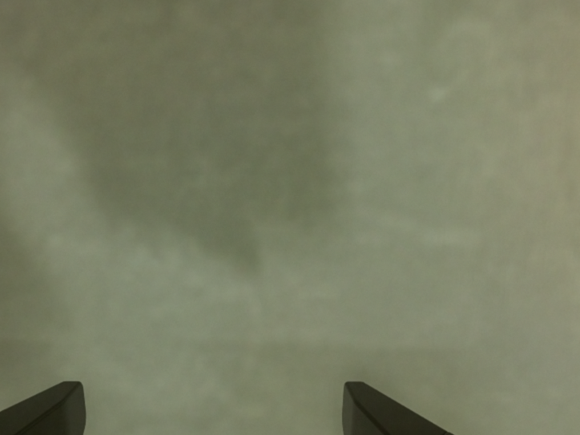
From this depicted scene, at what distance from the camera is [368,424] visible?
135mm

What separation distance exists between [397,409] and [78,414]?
6.5 cm

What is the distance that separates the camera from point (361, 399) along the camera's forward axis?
14.5 cm

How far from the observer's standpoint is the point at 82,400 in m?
0.16

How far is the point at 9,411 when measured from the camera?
0.439ft

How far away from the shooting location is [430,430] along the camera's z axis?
0.416 feet

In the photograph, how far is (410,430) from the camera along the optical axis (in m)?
0.13

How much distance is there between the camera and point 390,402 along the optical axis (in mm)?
143

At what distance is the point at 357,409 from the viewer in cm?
14.2

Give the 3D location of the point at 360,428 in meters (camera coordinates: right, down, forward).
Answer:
(0.013, 0.039, 0.140)

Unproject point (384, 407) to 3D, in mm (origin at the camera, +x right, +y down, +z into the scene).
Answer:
(17, 35, 140)

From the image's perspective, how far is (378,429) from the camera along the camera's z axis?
12.9 cm

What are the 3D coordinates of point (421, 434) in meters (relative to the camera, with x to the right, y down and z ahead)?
(0.021, 0.036, 0.125)
